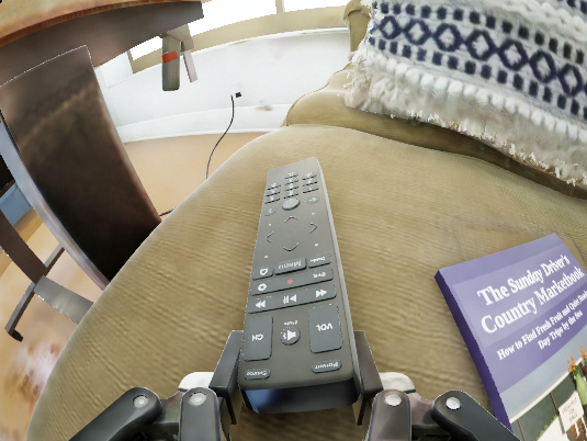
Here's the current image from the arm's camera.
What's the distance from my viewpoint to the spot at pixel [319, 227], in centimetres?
13.6cm
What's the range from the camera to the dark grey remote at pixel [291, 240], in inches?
5.3in
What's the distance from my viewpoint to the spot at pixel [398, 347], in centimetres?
12.0cm
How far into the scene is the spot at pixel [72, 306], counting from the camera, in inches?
24.8in
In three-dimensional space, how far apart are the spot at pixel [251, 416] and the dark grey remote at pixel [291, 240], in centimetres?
9.1cm
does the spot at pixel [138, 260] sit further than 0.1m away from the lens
Yep
